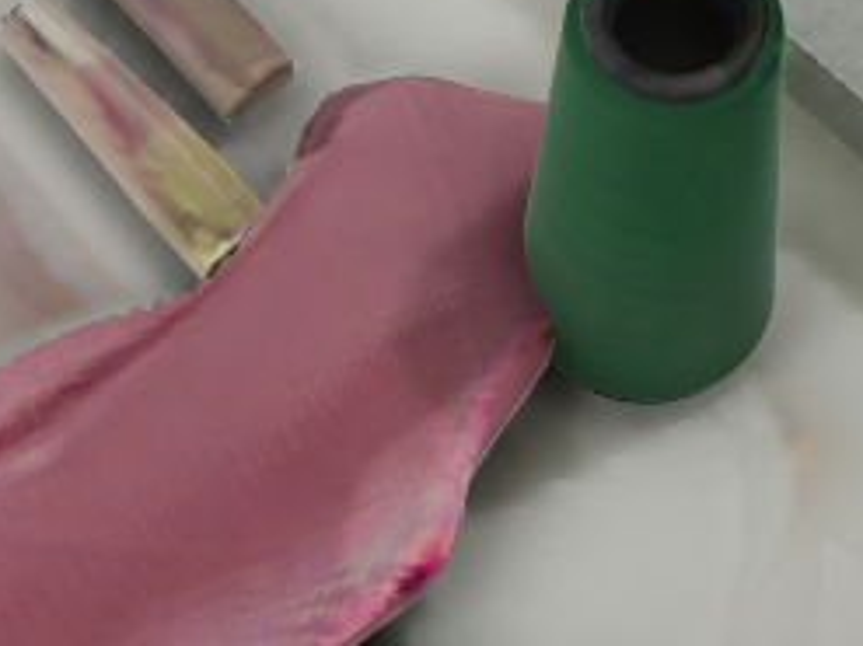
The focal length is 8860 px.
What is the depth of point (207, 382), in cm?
157.0
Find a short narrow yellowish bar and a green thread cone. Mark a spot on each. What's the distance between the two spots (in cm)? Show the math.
Short narrow yellowish bar: at (214, 197), depth ≈ 159.9 cm
Green thread cone: at (700, 103), depth ≈ 150.7 cm
Offset in the image plane ≈ 8.6 cm
Depth offset = 159.9 − 150.7 = 9.2 cm
Distance = √(offset in the image plane² + depth offset²) = √(8.6² + 9.2²) = 12.6 cm
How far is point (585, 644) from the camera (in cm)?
157.6
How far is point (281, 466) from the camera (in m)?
1.564
